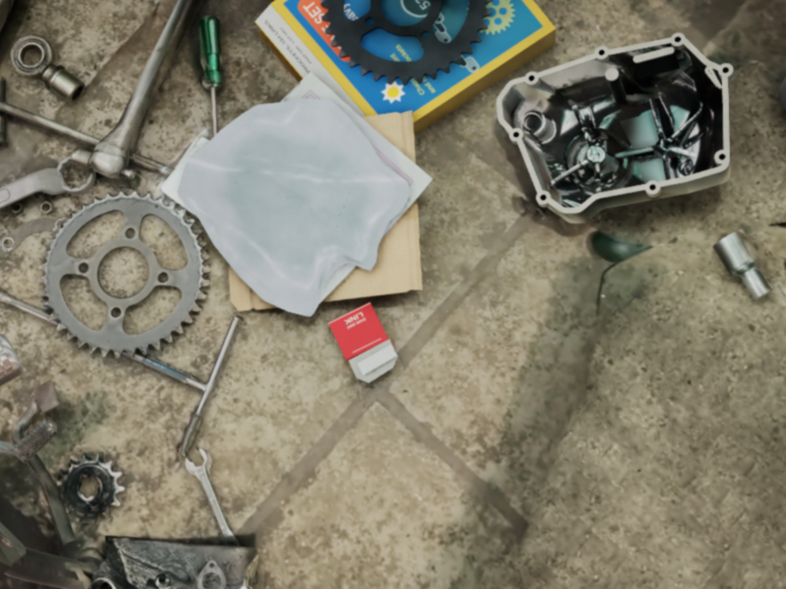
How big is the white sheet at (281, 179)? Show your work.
True span ≈ 21.6 cm
Endpoints: (232, 121), (352, 264)
Apparent span = √((352 − 232)² + (264 − 121)²) = 187 px
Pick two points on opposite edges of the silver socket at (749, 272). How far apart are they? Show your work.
True span ≈ 7.5 cm
Endpoints: (726, 236), (764, 296)
Apparent span = √((764 − 726)² + (296 − 236)²) = 71 px
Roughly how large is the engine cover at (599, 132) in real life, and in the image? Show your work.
True span ≈ 22.9 cm
Endpoints: (521, 154), (728, 96)
Apparent span = √((728 − 521)² + (154 − 96)²) = 215 px
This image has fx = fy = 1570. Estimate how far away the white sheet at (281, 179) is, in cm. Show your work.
Depth = focal length × true span ÷ apparent span = 1570 × 21.6 ÷ 187 = 181.3 cm
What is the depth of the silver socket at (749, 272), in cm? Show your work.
Depth = focal length × true span ÷ apparent span = 1570 × 7.5 ÷ 71 = 165.8 cm
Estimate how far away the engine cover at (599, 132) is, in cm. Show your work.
Depth = focal length × true span ÷ apparent span = 1570 × 22.9 ÷ 215 = 167.2 cm
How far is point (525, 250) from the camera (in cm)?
173.8
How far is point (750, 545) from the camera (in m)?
1.649
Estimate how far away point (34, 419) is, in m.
1.722
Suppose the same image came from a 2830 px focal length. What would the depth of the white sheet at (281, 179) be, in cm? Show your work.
Depth = focal length × true span ÷ apparent span = 2830 × 21.6 ÷ 187 = 326.9 cm
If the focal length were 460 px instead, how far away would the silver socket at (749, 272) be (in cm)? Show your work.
Depth = focal length × true span ÷ apparent span = 460 × 7.5 ÷ 71 = 48.6 cm
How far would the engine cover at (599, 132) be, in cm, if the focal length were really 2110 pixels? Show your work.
Depth = focal length × true span ÷ apparent span = 2110 × 22.9 ÷ 215 = 224.7 cm
